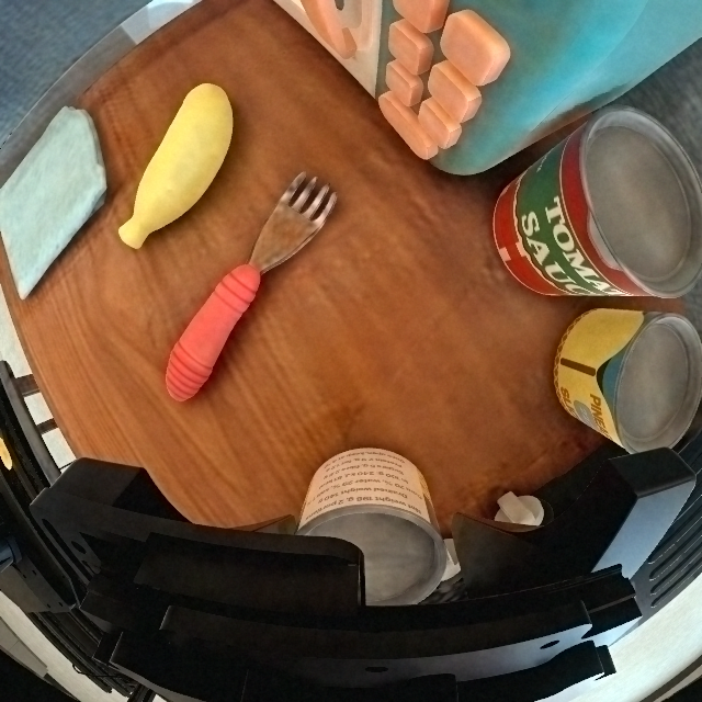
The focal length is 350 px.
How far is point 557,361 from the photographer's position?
6.22 inches

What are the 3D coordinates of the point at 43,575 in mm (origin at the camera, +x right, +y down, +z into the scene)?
(-287, 209, 185)

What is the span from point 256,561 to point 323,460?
14.2 cm

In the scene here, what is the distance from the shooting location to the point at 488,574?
0.313 feet

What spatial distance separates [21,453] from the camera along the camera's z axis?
21.5 cm

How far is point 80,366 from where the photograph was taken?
0.178 m

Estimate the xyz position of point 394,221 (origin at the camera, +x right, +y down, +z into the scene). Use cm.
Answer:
(2.1, -6.2, 15.7)

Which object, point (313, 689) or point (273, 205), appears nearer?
point (313, 689)

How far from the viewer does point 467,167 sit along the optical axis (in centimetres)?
11.4

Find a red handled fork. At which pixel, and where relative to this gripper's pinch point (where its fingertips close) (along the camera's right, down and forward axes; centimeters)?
(286, 234), offset (-4.1, -13.6, 0.8)

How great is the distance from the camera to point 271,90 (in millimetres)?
149

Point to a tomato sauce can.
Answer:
(546, 246)

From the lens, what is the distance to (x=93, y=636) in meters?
0.236

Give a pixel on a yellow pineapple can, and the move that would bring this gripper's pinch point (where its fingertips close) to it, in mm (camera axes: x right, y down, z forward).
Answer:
(588, 381), offset (94, -67, -20)

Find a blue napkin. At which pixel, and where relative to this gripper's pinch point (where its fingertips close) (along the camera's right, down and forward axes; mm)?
[58, 158], offset (-206, -209, 0)

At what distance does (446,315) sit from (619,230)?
9.1cm

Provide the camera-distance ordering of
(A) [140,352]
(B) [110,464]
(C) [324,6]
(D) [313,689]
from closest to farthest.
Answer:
(D) [313,689] < (B) [110,464] < (C) [324,6] < (A) [140,352]

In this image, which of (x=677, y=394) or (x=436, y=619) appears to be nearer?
(x=436, y=619)

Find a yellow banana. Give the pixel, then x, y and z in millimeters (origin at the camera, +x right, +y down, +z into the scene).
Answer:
(195, 168), at (-72, -85, 135)

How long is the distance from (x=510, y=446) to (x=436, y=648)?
0.166 m

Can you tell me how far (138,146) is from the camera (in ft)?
0.513

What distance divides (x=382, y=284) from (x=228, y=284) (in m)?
0.072
